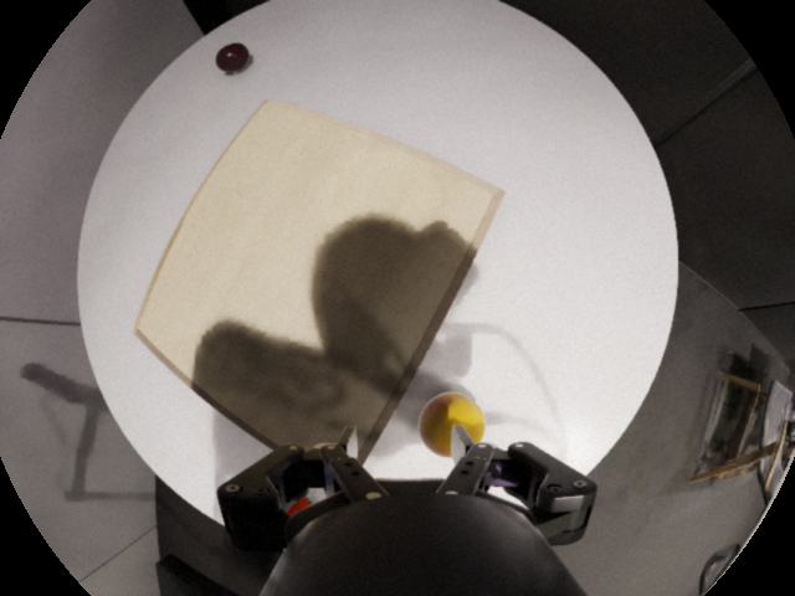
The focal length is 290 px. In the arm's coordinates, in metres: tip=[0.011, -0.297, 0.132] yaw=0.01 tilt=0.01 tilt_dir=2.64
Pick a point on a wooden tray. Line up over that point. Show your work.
Wooden tray: at (339, 291)
Spot straight below the gripper: (403, 403)
Offset right in the image ≈ -0.051 m
Offset up in the image ≈ 0.104 m
Image right, in the arm's axes = (cos(yaw), sin(yaw)) = (cos(0.01), sin(0.01)) = (1.000, 0.010)
Image up, in the arm's axes = (-sin(yaw), cos(yaw)) = (-0.010, 1.000)
Move = offset right × image right + offset up × image up = -0.051 × (1.000, 0.010) + 0.104 × (-0.010, 1.000) = (-0.052, 0.103) m
Target = tip + move = (0.011, -0.297) + (-0.052, 0.103) = (-0.041, -0.194) m
Distance to move = √((-0.052)² + 0.103²) = 0.115 m
Lined up already (within 0.02 m)? 0.115 ≥ 0.02, so no
